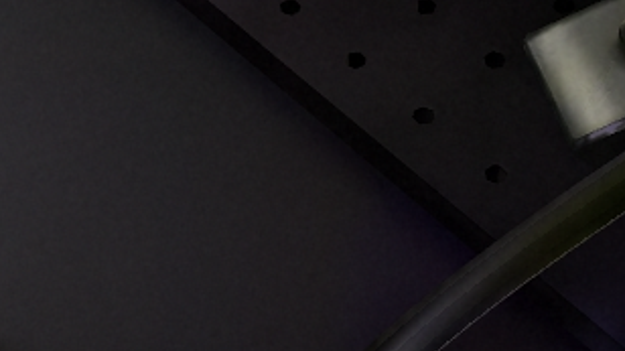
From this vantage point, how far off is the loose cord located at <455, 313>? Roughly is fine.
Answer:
~41 cm
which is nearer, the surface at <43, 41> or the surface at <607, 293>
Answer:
the surface at <607, 293>
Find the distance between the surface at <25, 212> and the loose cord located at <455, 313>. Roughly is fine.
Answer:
~14 cm
